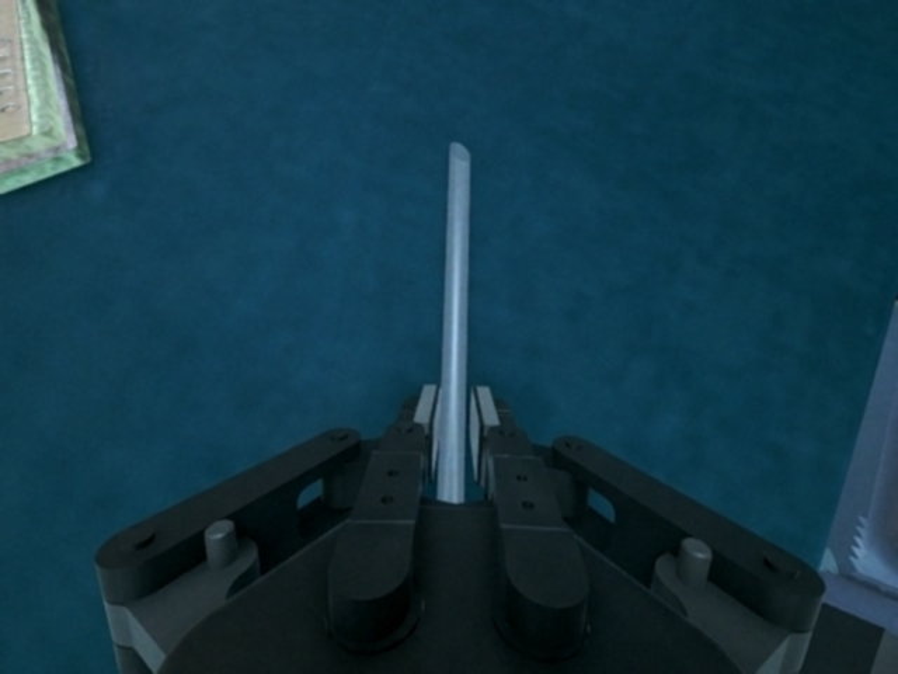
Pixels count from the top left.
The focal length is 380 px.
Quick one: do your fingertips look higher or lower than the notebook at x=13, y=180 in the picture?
lower
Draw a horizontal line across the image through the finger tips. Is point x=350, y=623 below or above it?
below
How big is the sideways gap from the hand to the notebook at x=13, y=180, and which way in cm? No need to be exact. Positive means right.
-22
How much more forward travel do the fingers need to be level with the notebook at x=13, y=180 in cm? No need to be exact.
6
